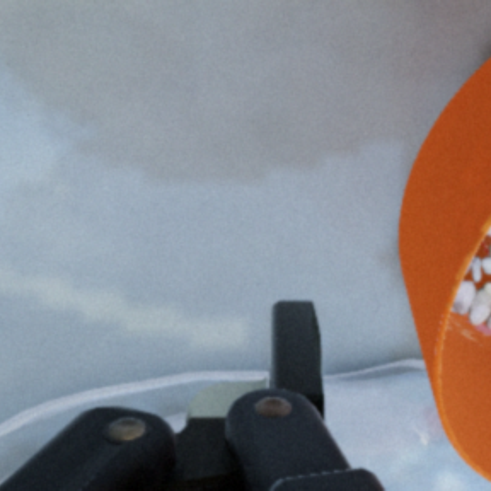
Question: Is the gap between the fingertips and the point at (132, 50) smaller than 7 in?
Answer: yes

